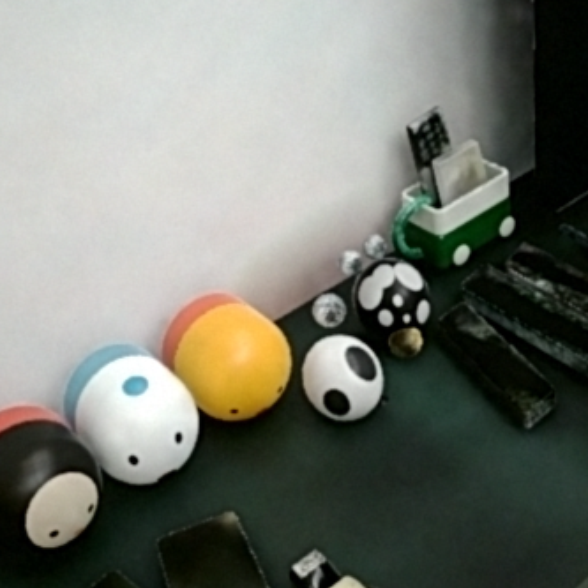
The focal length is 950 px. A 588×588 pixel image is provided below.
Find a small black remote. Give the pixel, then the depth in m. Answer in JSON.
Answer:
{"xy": [491, 368], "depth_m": 0.875}

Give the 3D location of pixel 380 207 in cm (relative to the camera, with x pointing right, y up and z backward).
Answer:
(9.6, 9.6, -105.9)

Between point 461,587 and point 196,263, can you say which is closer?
point 461,587

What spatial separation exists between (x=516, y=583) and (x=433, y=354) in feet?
0.906

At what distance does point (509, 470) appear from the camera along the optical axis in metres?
0.801

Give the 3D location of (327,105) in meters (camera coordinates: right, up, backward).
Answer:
(0.034, 0.188, -0.954)

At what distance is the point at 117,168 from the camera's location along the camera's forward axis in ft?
2.767

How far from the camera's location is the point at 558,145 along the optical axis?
38.12 inches

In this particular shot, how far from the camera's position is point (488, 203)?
103.2 centimetres

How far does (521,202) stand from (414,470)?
1.419 ft

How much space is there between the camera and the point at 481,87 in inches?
42.36

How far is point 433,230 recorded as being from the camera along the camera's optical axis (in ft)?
3.317

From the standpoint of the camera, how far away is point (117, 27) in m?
0.790

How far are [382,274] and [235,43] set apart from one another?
25.5 cm

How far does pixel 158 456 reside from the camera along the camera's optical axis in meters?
0.807

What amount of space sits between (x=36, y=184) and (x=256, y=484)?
0.319 m

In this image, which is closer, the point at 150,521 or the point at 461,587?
the point at 461,587
